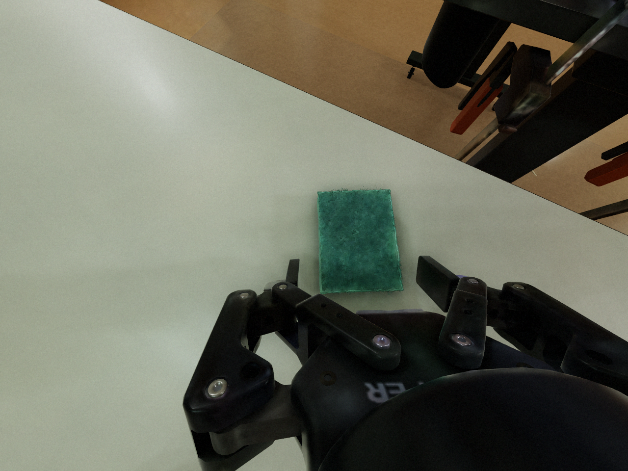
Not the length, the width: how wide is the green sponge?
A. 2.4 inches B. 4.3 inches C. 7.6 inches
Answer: A. 2.4 inches
